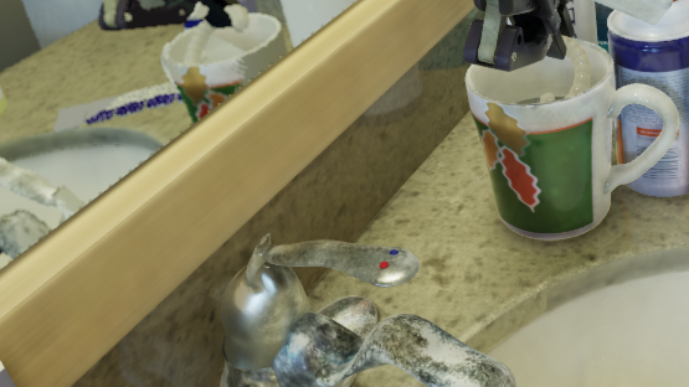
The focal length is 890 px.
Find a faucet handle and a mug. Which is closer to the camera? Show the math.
Faucet handle: pixel (252, 295), depth ≈ 43.9 cm
Mug: pixel (545, 196), depth ≈ 55.4 cm
Compare the depths: 43.9 < 55.4
Answer: faucet handle
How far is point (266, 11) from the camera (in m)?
0.53
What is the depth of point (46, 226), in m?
0.41
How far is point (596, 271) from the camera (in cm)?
54.9
